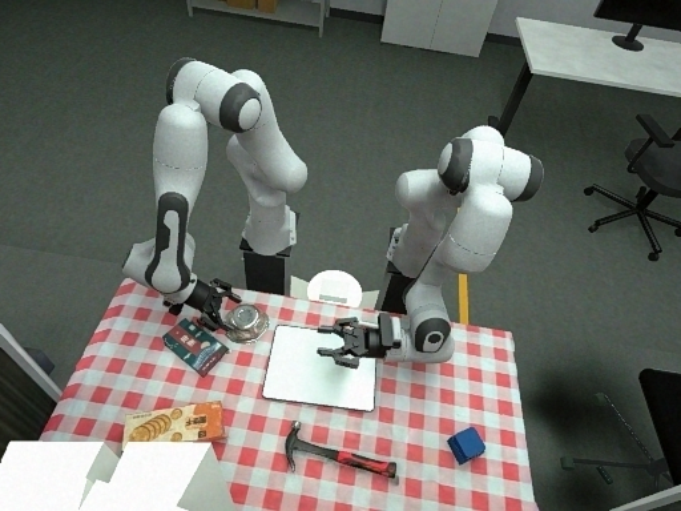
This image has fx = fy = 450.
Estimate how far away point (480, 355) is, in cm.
132.6
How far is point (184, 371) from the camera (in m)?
1.20
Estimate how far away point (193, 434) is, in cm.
105.4
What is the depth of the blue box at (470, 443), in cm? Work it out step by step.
Real size: about 8.3 cm
Opposite edges: (452, 452), (481, 438)
Size in pixels = sqrt((481 - 452)^2 + (452 - 438)^2) = 32 px
Distance from the camera = focal length * real size / size in pixels = 450 * 8.3 / 32 = 116.7 cm
